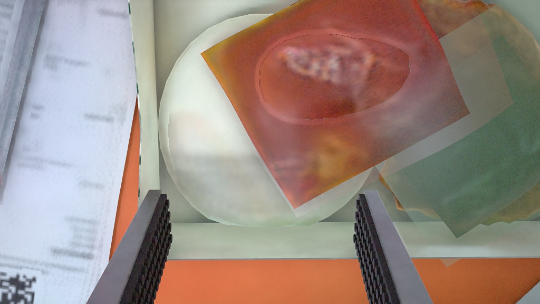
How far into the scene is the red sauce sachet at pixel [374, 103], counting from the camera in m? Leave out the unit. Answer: 0.193
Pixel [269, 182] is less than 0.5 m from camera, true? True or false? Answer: true
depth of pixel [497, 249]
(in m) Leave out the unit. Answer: 0.207
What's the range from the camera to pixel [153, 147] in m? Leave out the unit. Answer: 0.228
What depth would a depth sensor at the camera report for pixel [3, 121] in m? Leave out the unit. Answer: 0.230
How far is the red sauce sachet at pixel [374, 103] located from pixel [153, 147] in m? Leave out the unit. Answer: 0.092
